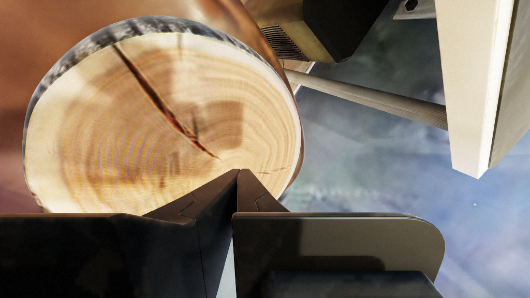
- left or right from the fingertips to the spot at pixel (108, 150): Left
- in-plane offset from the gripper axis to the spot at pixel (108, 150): Left by 16.4 cm; down by 2.8 cm
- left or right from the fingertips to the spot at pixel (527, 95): Right
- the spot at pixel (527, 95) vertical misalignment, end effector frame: Up by 3.0 cm
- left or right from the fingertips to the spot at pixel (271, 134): Right
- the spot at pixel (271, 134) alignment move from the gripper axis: Right by 2.2 cm; down by 3.3 cm
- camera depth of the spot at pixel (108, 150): 22.4 cm
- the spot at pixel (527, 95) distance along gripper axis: 15.1 cm
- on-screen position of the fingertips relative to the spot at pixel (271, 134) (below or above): Below
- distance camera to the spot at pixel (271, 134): 31.0 cm
